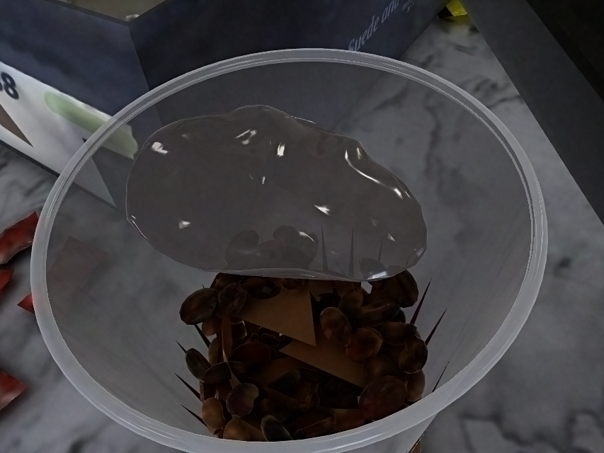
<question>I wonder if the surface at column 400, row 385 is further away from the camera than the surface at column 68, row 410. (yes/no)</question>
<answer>no</answer>
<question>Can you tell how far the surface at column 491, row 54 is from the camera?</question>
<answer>roughly 335 mm</answer>
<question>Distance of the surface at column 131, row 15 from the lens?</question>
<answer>roughly 376 mm</answer>
